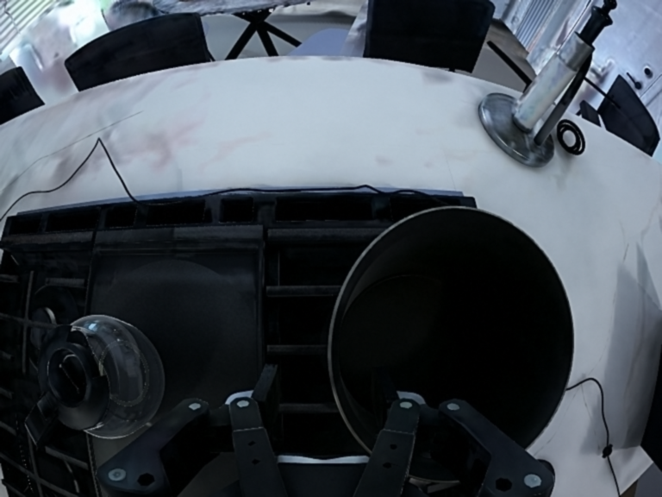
As seen in the photo, which lies farther from the camera: the spot at pixel [651, 285] or the glass coffee carafe @ [115, 377]? Return JSON. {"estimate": "spot at pixel [651, 285]"}
As seen in the photo, which lies farther from the camera: the spot at pixel [326, 229] or the spot at pixel [558, 301]? Return JSON. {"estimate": "spot at pixel [326, 229]"}
As seen in the photo, which lies farther from the camera: the spot at pixel [79, 216] or the spot at pixel [197, 489]? Return JSON. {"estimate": "spot at pixel [79, 216]"}
As seen in the photo, which lies farther from the camera: the spot at pixel [158, 59] or the spot at pixel [2, 282]? Return JSON. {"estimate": "spot at pixel [158, 59]"}
